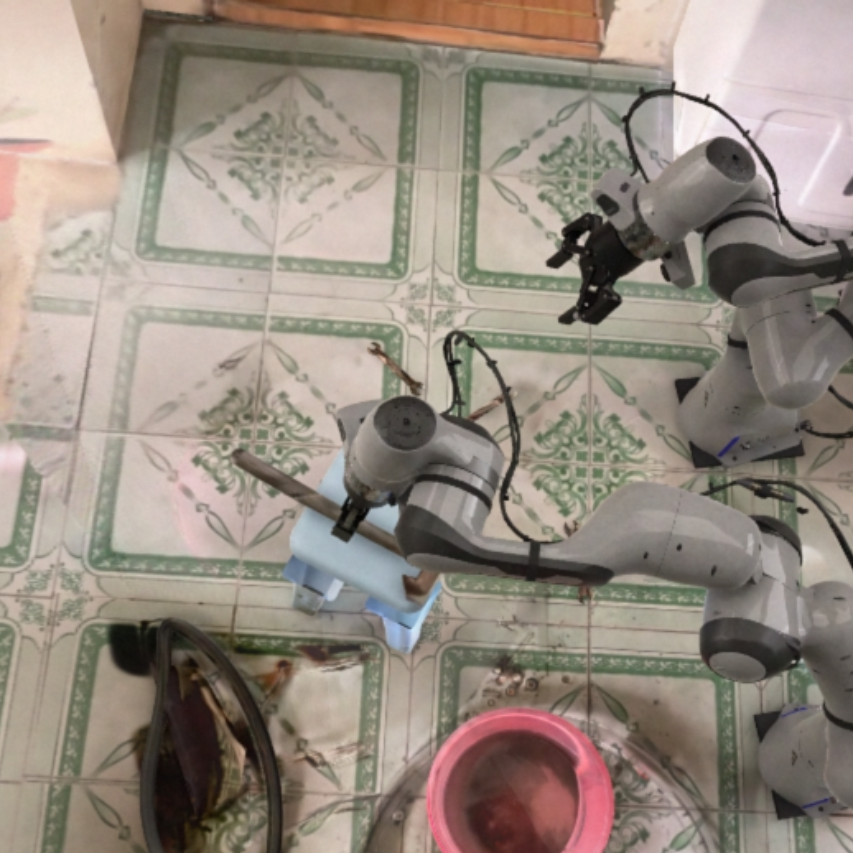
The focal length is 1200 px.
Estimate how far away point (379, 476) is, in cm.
142.4
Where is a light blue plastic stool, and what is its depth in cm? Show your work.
Location: (346, 560)
Endpoints: (291, 552), (423, 621)
Size in the image = sqrt((423 - 291)^2 + (621 - 552)^2) = 149 px
Physical size ≈ 22.6 cm
Distance = focal length * physical size / size in the image = 1200 * 22.6 / 149 = 182.0 cm
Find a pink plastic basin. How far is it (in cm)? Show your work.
Location: (506, 776)
Endpoints: (426, 802), (613, 802)
Size in the image = 613 - 426 = 187 px
Physical size ≈ 28.2 cm
Distance = focal length * physical size / size in the image = 1200 * 28.2 / 187 = 181.0 cm
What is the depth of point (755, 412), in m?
1.985
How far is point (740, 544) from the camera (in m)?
1.373
